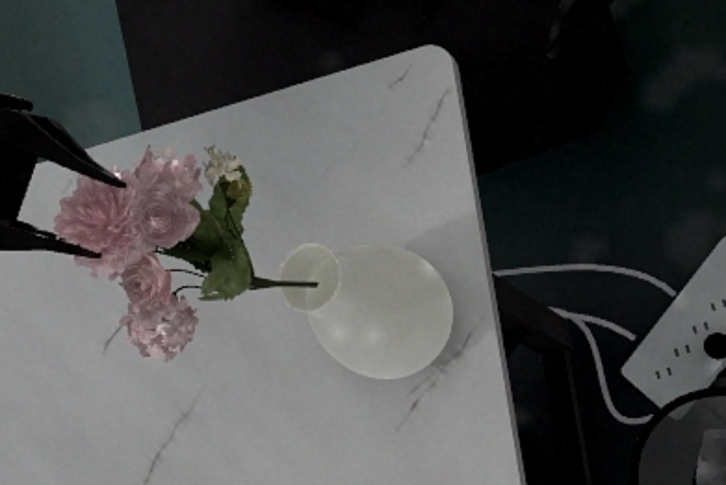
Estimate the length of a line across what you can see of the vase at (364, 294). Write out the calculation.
Real span ~ 11.2 cm
Edge pixels: (362, 375), (366, 245)
Apparent span = sqrt((366 - 362)**2 + (375 - 245)**2) = 130 px
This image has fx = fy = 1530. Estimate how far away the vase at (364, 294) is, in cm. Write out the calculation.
Distance from the camera = focal length * real span / apparent span = 1530 * 11.2 / 130 = 131.8 cm
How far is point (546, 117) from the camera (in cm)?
191.9
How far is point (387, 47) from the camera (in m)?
1.940
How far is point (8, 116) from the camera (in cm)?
94.0
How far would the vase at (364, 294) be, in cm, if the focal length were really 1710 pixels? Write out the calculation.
Distance from the camera = focal length * real span / apparent span = 1710 * 11.2 / 130 = 147.3 cm
